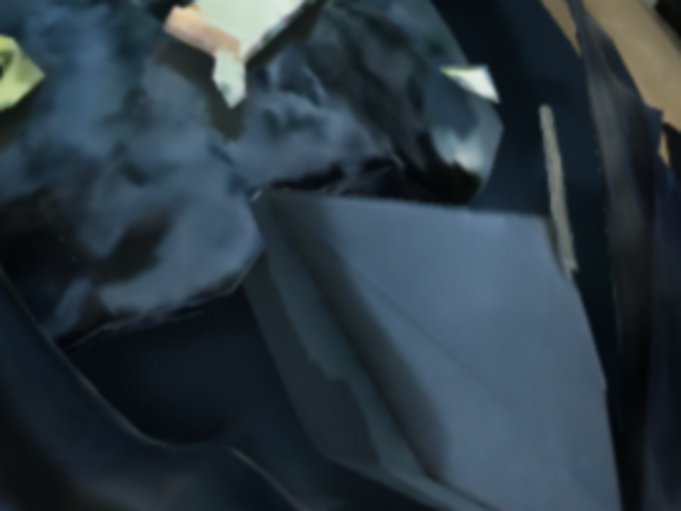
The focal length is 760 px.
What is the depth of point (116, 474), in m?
0.12
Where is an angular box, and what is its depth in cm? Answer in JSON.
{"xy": [364, 316], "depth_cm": 16.0}
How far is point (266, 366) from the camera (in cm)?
21.3
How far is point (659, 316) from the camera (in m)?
0.23
